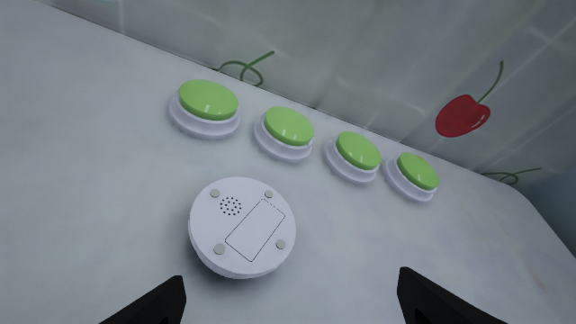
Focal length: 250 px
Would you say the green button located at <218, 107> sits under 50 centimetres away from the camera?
Yes.
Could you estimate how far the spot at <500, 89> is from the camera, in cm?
42.9 centimetres.
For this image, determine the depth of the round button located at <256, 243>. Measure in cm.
19.5 centimetres.
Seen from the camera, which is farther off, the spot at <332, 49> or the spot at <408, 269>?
The spot at <332, 49>.
